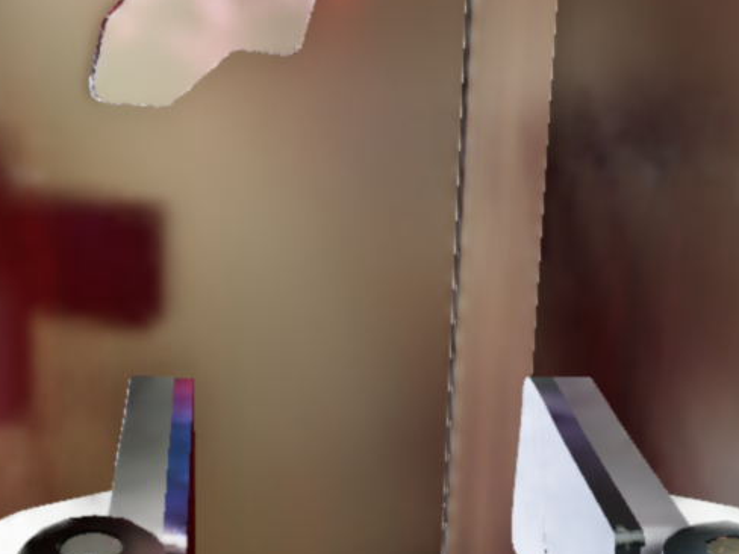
* **the spot at pixel x=585, y=282 separation from fingertips:** 0.09m
* **closer_to_gripper the spot at pixel x=217, y=158 or the spot at pixel x=630, y=91:** the spot at pixel x=217, y=158
